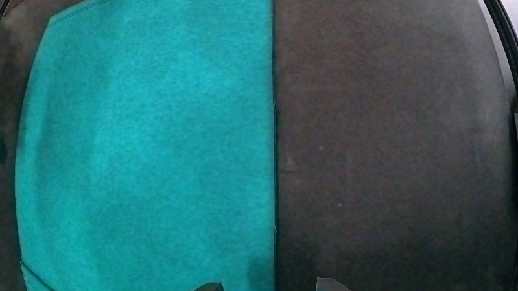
how far left or right do the fingers have to go to be in line with pixel [211, 208]
Report lengths in m.
0.036 left
How far left/right must the TCP travel to sit in line with pixel [227, 10]? Report lengths in m.
0.032 left
How far up or down in the gripper frame must the TCP shift to be aligned with pixel [211, 208]? Report lengths in m.
0.034 up
For pixel [405, 243], what's the left/right correction for the gripper? Report lengths in m.
0.097 right
Would pixel [405, 243] remain out ahead of the end effector after it moves 0.064 m forward? Yes or no?
no
According to the camera on the gripper, do we move up or down to point at pixel [227, 10]?
up
What distance along the pointing axis separates the jaws from pixel [227, 10]? Report lengths in m.
0.065
What is the forward (approach-axis) distance from the jaw tips to pixel [211, 208]? Report lengths in m.
0.034
